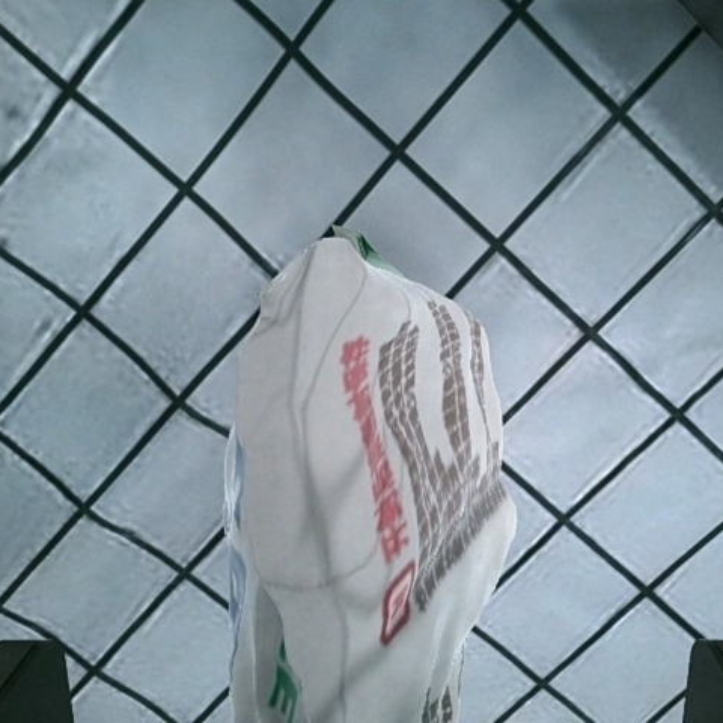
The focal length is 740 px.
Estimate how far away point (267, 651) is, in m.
0.10
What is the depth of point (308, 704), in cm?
7.1
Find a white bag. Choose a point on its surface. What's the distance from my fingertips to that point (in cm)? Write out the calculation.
Where the fingertips would meet: pixel (379, 666), depth ≈ 10.8 cm
White bag: pixel (386, 476), depth ≈ 8.4 cm
Ahead = object depth - fingertip depth = 8.4 - 10.8 = -2.4 cm
Right of the fingertips ≈ 0.2 cm
Down from the fingertips ≈ -3.1 cm
Straight-line distance = sqrt(ahead^2 + right^2 + down^2) = sqrt((-2.4)^2 + 0.2^2 + (-3.1)^2) = 3.9 cm
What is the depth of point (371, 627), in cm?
8.1
